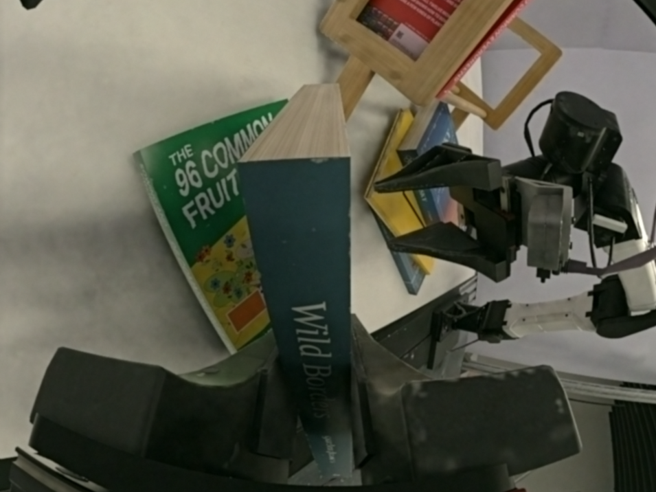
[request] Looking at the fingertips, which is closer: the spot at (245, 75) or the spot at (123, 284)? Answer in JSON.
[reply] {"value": "spot at (123, 284)"}
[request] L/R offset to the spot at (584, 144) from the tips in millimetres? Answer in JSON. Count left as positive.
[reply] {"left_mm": -212}
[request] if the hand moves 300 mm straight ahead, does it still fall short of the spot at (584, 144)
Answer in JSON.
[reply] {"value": false}
